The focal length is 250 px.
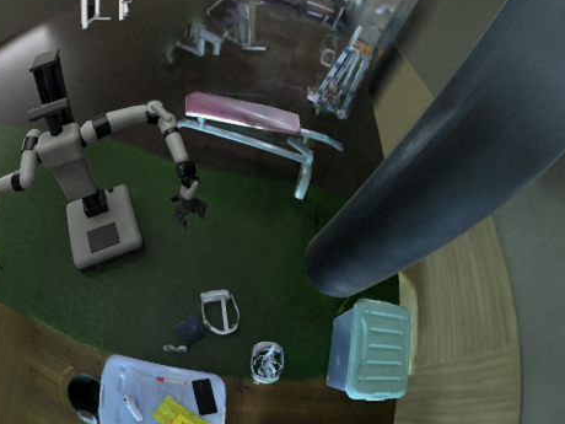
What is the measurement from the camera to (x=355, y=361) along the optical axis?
113.8 cm

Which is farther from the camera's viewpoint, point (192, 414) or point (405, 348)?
point (405, 348)

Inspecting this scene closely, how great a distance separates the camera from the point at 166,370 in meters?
0.902

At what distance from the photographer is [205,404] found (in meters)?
0.861

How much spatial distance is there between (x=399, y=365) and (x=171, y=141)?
163.0 cm

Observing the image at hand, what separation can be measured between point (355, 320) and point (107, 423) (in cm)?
139.1

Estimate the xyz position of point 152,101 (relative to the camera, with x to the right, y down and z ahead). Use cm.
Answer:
(-50.3, -43.4, 83.4)

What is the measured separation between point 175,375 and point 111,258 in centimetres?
81.1

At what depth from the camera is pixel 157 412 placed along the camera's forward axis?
767 mm

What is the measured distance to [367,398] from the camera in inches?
41.02

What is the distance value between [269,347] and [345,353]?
17.73 inches

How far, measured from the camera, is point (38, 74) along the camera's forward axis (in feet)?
1.656

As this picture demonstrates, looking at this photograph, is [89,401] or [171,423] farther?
[89,401]

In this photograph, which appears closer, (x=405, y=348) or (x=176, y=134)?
(x=176, y=134)

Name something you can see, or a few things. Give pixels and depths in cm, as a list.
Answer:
- yellow wet wipe packet (162,417): 75.8 cm
- dark purple block (189,329): 125.9 cm
- black phone (200,398): 87.0 cm
- light blue storage box lid (120,381): 79.0 cm

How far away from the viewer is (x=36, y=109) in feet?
1.763

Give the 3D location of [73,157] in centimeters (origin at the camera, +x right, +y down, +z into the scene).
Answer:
(-84.1, -22.3, 75.8)

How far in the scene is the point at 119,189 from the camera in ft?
4.707
